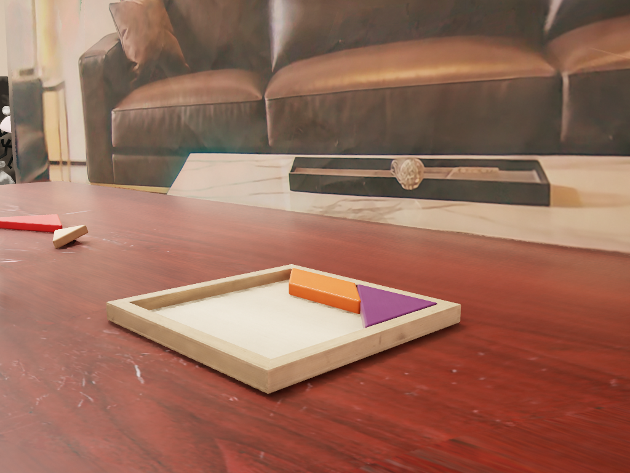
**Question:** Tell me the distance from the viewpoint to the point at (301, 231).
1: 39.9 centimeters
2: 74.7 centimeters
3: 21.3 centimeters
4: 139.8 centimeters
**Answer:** 2: 74.7 centimeters

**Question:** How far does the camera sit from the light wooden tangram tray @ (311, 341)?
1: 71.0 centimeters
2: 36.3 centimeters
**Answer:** 2: 36.3 centimeters

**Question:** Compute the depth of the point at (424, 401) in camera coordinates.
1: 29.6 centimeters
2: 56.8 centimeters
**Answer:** 1: 29.6 centimeters

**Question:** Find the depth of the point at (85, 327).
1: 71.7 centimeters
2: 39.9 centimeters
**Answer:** 2: 39.9 centimeters

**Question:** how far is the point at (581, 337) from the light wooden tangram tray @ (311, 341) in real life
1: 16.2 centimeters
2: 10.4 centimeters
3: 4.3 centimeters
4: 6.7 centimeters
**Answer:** 1: 16.2 centimeters

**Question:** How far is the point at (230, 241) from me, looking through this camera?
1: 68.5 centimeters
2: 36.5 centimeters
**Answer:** 1: 68.5 centimeters

